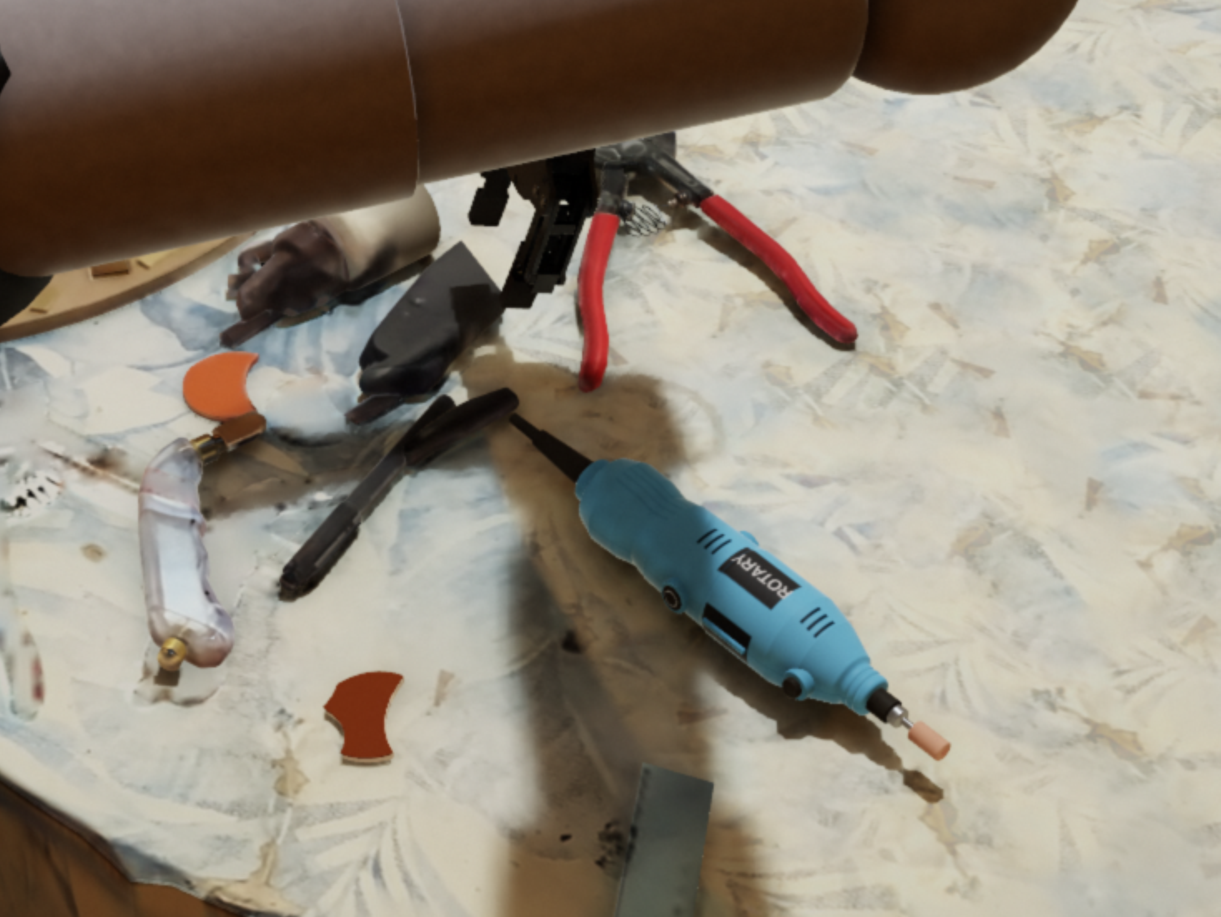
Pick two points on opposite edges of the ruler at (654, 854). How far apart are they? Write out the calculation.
Actual size ≈ 3.0 cm
Edges: (627, 850), (701, 863)
Size in pixels = √((701 − 627)² + (863 − 850)²) = 75 px
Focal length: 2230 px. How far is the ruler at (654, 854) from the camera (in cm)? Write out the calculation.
Distance from the camera = focal length × actual size / size in pixels = 2230 × 3.0 / 75 = 89.2 cm
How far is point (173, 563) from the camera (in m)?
1.024
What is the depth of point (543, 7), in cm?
57.4
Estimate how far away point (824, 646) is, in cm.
94.7
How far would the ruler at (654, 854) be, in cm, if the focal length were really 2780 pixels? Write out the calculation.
Distance from the camera = focal length × actual size / size in pixels = 2780 × 3.0 / 75 = 111.2 cm
